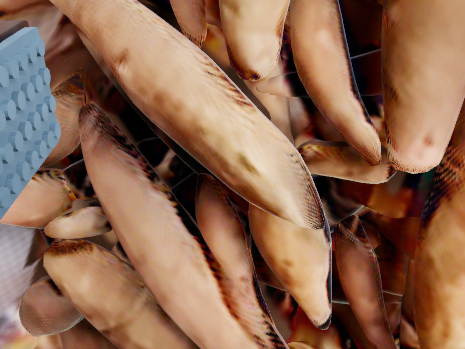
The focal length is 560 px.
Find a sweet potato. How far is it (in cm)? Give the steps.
Position in the image: (313, 40)
Opposite edges: (299, 77), (350, 62)
Span in the image = sqrt((350 - 299)^2 + (77 - 62)^2) = 53 px
True span ≈ 1.7 cm
Depth = focal length * true span / span in the image = 560 * 1.7 / 53 = 18.0 cm
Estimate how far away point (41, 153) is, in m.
0.096
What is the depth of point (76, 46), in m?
0.252
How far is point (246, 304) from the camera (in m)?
0.198
